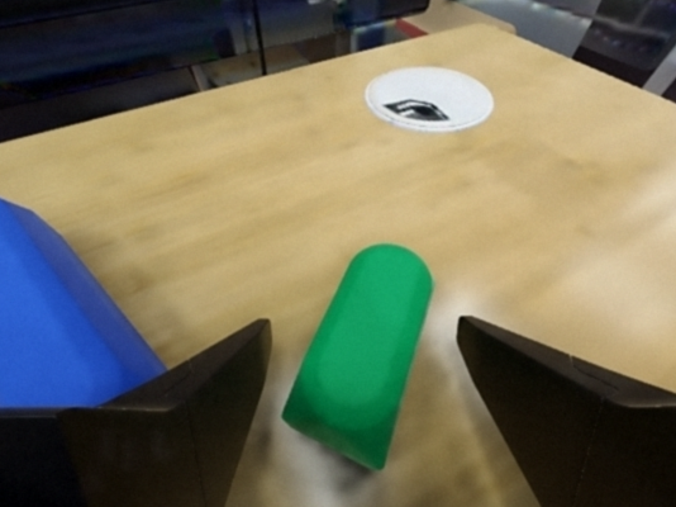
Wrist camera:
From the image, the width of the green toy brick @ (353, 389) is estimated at 2.8 cm.
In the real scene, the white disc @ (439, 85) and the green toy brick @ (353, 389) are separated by 24.3 cm, point to point.
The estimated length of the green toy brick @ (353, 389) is 6.1 cm.
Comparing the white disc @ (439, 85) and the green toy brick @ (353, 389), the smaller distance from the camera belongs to the green toy brick.
